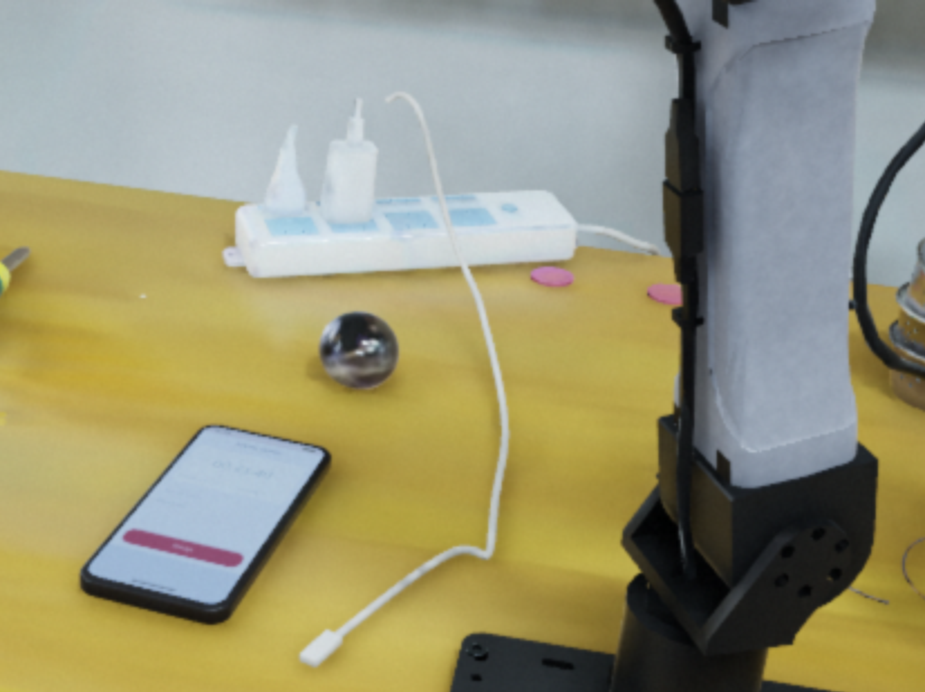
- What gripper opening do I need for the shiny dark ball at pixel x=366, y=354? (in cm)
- I'd estimate 4.8 cm.
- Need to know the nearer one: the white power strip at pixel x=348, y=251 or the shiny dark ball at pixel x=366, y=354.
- Closer: the shiny dark ball
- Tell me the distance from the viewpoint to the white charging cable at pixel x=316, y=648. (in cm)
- That's 76.4 cm.
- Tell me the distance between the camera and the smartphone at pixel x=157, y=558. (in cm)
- Depth: 81.5 cm.
